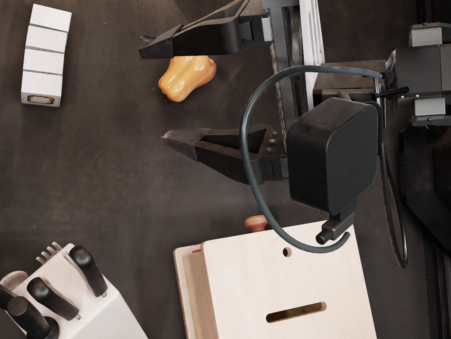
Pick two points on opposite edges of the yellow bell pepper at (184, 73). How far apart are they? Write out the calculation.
True size ≈ 6.0 cm
Endpoints: (161, 90), (208, 57)
Apparent size = √((208 - 161)² + (90 - 57)²) = 57 px
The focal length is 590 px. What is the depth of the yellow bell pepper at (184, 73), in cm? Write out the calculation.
Distance = focal length · true size / apparent size = 590 · 6.0 / 57 = 62.1 cm
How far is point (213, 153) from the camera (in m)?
0.41
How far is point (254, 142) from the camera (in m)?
0.43
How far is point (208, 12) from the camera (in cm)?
67.4
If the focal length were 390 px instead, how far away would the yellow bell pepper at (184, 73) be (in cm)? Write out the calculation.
Distance = focal length · true size / apparent size = 390 · 6.0 / 57 = 41.1 cm
